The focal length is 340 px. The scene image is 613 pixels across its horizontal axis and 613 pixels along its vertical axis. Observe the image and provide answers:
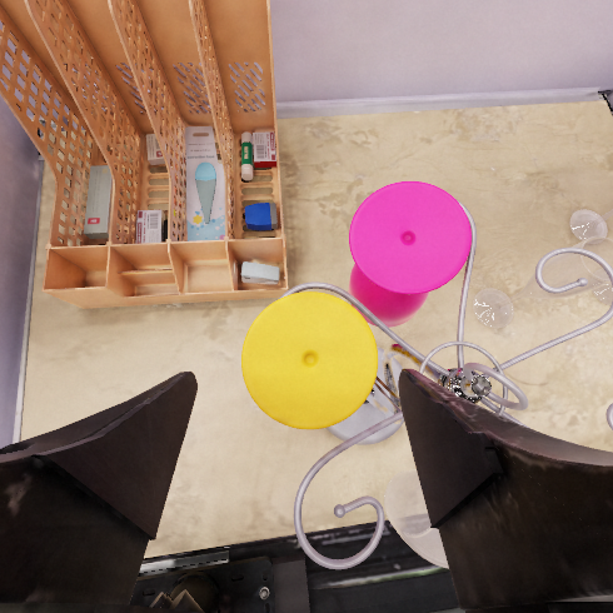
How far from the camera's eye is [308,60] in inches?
23.05

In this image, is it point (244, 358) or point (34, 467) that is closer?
point (34, 467)

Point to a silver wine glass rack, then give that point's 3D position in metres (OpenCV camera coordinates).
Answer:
(367, 424), at (0.090, 0.173, 0.485)

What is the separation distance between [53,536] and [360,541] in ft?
1.634

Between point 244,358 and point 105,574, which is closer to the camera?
point 105,574

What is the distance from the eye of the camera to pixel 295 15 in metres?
0.515

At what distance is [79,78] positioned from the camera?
1.391 ft

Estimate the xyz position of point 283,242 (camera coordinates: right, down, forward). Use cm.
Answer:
(-3.2, -9.2, 48.3)

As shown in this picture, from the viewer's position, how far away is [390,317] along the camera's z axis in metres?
0.314

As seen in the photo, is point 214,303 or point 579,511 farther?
point 214,303

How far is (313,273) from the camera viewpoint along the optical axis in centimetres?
56.8

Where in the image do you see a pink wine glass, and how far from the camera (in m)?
[413, 263], 0.212 m

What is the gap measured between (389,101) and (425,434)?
740mm

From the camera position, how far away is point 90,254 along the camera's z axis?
0.490 meters

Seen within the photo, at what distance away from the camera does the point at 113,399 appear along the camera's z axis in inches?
19.77

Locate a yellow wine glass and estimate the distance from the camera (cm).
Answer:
(293, 354), 18.7 cm

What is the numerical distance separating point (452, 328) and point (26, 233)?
2.388 feet

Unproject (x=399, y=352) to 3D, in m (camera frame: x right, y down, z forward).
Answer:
(0.075, 0.037, 0.267)

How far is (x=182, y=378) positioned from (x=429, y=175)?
631mm

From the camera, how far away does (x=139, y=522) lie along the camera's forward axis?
0.103 meters
